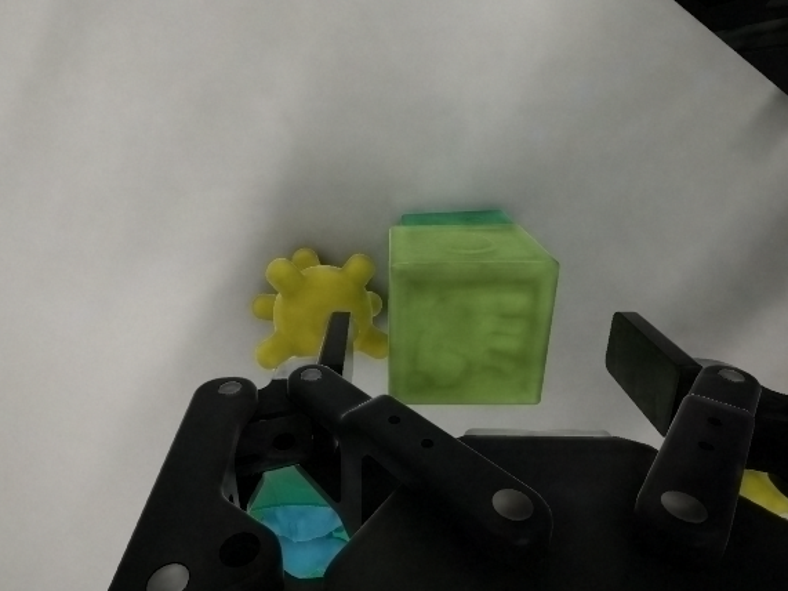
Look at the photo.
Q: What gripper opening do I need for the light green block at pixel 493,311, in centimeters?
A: 5.4 cm.
